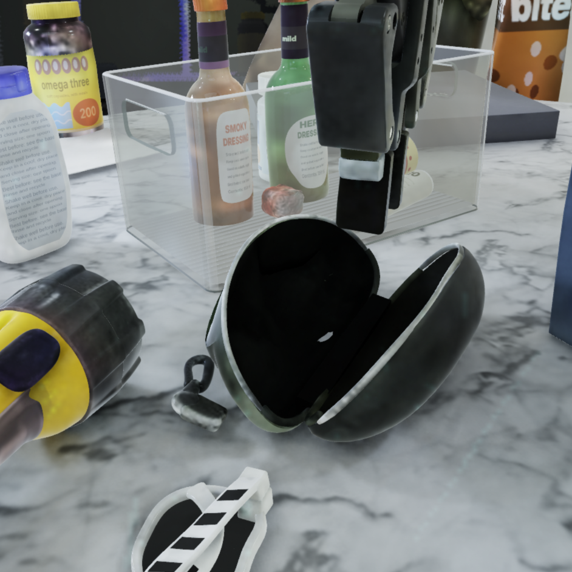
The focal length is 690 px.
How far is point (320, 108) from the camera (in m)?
0.26
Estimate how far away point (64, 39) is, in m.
0.80
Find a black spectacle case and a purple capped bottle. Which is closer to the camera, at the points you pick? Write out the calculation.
Black spectacle case: at (292, 271), depth ≈ 40.7 cm
Purple capped bottle: at (25, 140), depth ≈ 47.6 cm
Compare the depths: 40.7 < 47.6
Closer to the camera: black spectacle case
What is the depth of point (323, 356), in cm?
35.5
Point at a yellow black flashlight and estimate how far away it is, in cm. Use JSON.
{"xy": [11, 395], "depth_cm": 27.0}
